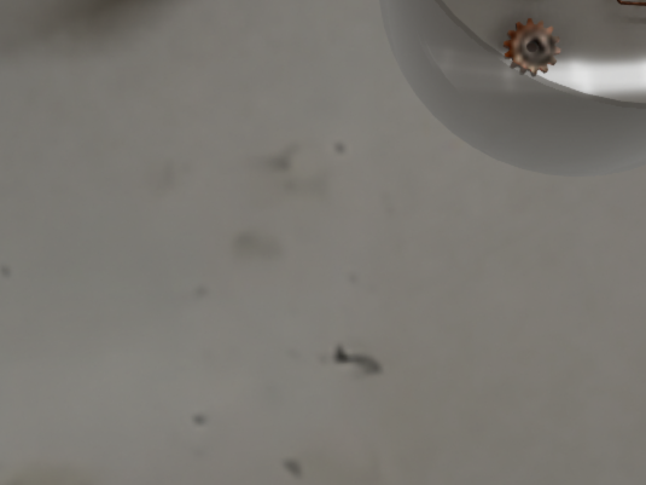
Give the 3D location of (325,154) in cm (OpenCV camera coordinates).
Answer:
(0.1, -1.8, 28.0)

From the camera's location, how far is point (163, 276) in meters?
0.279

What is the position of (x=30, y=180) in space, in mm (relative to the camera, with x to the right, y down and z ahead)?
(-60, -13, 282)

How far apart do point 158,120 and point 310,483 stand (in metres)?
0.081

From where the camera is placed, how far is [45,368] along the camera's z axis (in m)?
0.279

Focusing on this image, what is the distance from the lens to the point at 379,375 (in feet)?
0.905

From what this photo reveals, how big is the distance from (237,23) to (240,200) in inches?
1.44

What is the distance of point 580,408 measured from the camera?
27.4 cm

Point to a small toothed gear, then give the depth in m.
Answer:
[534, 30], 0.275 m

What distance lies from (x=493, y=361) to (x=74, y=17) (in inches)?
4.42

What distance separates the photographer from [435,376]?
0.904ft

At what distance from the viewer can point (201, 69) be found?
0.926 feet

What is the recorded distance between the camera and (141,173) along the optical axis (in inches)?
11.07

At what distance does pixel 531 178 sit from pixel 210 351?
7.5 centimetres

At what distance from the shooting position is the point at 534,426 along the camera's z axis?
27.4 centimetres
